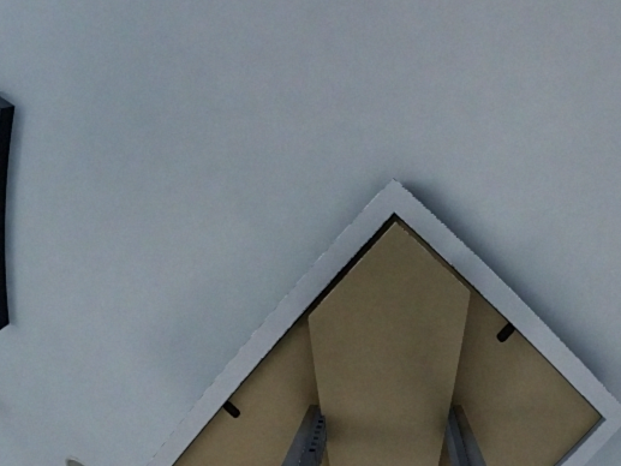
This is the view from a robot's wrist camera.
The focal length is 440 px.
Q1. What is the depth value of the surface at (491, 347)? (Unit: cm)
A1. 16.1 centimeters.

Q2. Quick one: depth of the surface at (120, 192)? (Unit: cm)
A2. 23.6 centimeters.

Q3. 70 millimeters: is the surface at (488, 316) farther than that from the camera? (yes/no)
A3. Yes.

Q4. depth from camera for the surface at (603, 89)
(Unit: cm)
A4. 13.8 centimeters.

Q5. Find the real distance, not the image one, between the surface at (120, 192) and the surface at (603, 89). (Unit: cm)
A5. 24.3 centimeters.

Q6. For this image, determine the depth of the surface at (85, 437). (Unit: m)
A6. 0.350 meters.

